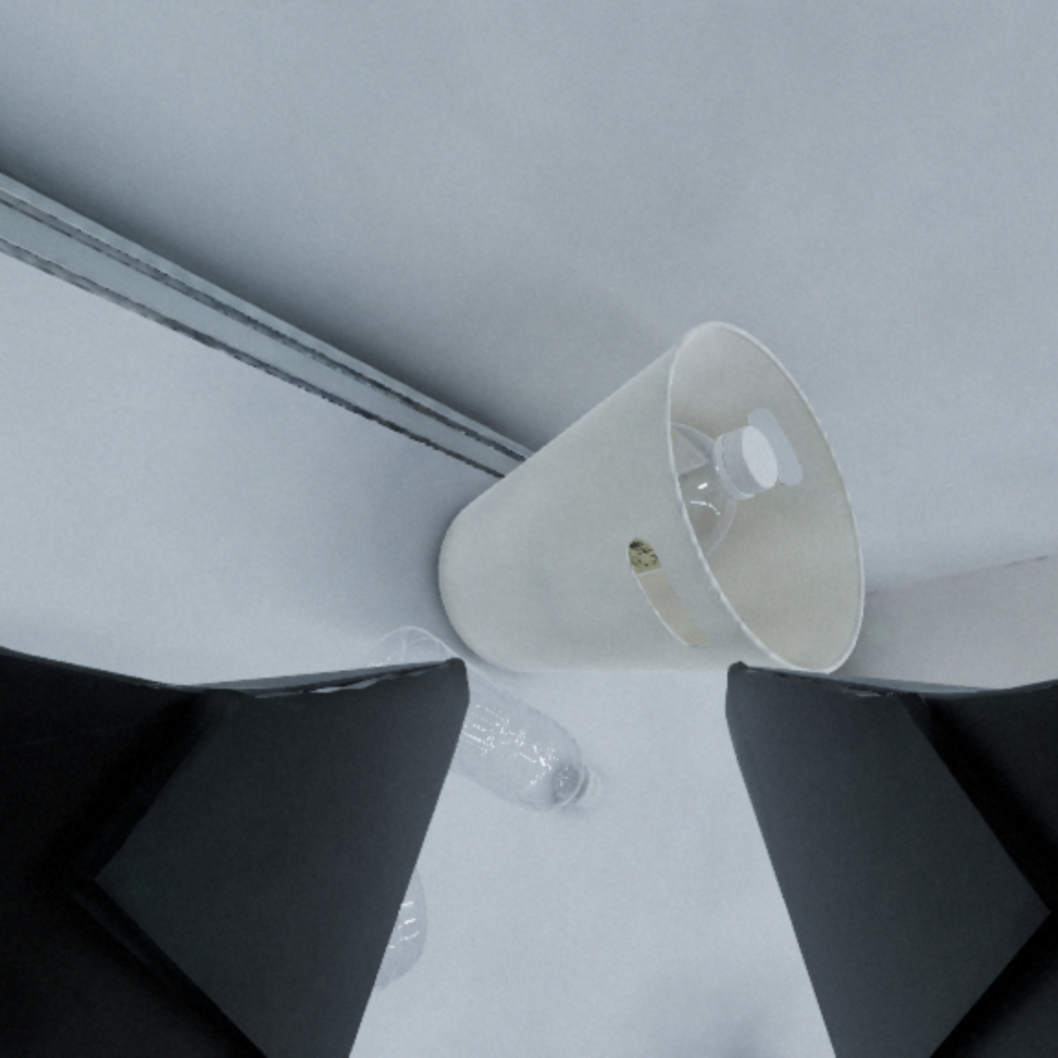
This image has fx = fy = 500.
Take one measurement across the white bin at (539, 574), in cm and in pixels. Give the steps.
True span: about 25.3 cm
Edge pixels: (479, 496), (850, 498)
Span in pixels = sqrt((850 - 479)^2 + (498 - 496)^2) = 371 px
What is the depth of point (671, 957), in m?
0.44
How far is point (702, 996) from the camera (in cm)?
44.8
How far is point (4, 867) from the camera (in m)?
0.03
